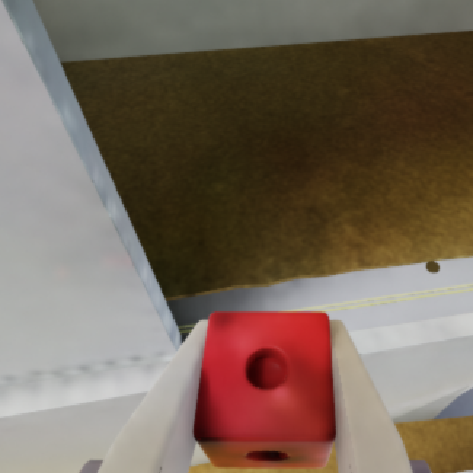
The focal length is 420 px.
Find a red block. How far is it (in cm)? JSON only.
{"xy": [280, 424], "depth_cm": 9.9}
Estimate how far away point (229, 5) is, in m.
0.413
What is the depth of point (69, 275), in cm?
16.5
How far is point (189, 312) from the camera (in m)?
0.260
